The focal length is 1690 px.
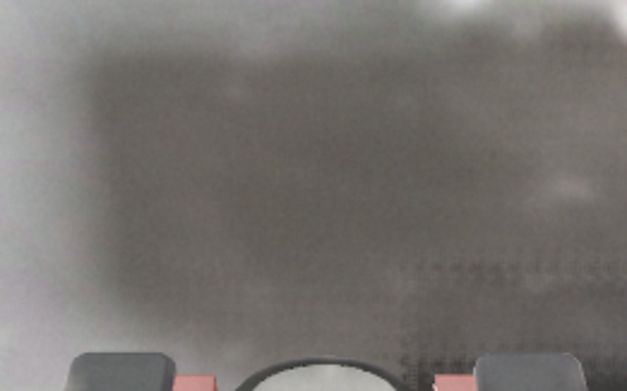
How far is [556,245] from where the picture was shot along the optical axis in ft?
0.605

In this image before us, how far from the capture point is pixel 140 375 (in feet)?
0.279

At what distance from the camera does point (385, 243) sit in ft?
0.609

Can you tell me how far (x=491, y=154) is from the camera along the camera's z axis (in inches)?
6.97

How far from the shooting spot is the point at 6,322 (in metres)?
0.197

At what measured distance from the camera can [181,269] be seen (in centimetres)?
19.0

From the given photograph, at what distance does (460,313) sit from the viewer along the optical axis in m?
0.191

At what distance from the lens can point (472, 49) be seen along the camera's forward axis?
169 millimetres

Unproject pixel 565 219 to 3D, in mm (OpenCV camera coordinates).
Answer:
(27, 3, 182)

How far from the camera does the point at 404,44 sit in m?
0.169

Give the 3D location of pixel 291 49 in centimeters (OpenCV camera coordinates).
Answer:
(-0.2, -1.5, 17.0)
